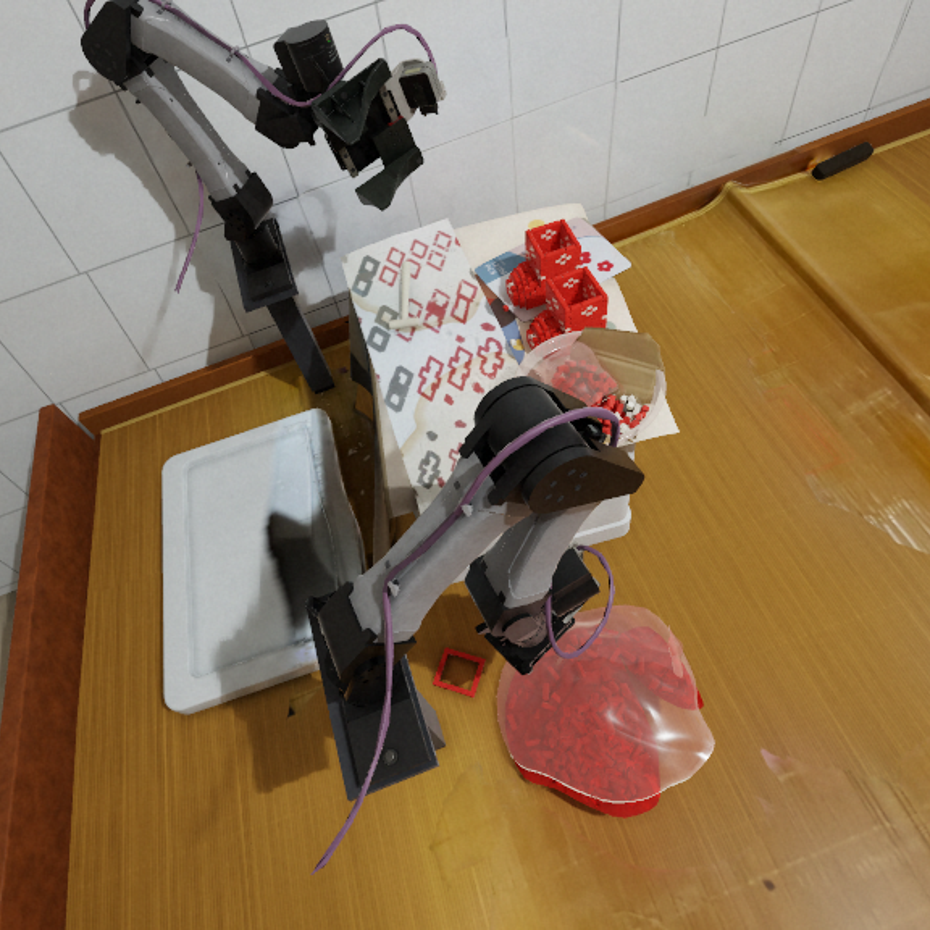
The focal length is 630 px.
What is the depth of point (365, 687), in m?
0.60
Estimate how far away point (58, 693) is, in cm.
108.1
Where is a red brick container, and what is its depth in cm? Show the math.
Pixel: (557, 241)
Endpoints: (508, 295), (571, 229)
Apparent size = √((571 - 508)² + (295 - 229)²) = 91 px
True size ≈ 13.2 cm
Depth = focal length · true size / apparent size = 630 · 13.2 / 91 = 91.4 cm
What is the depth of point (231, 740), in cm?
103.9
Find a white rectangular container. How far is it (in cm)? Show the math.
Pixel: (244, 604)
Endpoints: (163, 585), (359, 532)
Apparent size = √((359 - 163)² + (585 - 532)²) = 203 px
True size ≈ 38.1 cm
Depth = focal length · true size / apparent size = 630 · 38.1 / 203 = 118.2 cm
